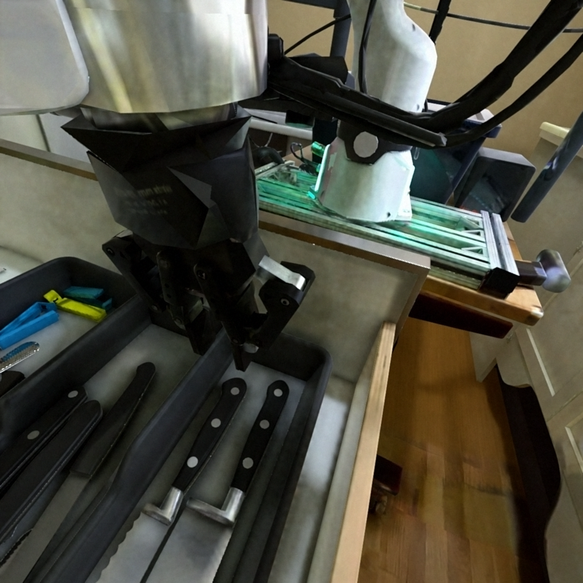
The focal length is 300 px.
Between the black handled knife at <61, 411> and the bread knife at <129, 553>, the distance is 12.4 cm.
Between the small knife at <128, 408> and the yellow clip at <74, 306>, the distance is 15.7 cm.
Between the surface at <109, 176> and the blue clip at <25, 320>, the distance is 29.0 cm.
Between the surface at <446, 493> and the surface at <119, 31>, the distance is 118.6 cm.
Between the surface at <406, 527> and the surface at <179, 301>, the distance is 98.1 cm.
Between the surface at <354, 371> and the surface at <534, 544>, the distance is 100.0 cm.
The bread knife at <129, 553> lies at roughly 18.9 cm from the camera.
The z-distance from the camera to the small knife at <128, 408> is 25.9 cm.
